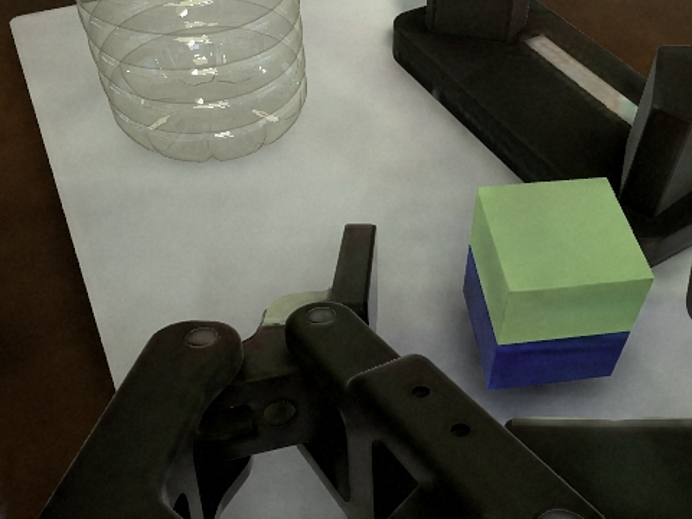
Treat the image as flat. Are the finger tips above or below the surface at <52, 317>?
Above.
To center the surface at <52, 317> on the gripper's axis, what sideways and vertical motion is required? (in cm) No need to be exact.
13cm to the left; 3cm down.
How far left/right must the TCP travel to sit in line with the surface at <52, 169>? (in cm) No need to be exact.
14cm to the left.
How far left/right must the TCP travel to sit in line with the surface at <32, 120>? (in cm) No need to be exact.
16cm to the left.
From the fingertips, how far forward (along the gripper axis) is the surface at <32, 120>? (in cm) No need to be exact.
10cm.
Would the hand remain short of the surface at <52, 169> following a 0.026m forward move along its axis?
Yes.
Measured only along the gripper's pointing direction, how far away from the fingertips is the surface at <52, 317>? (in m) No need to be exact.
0.02m.
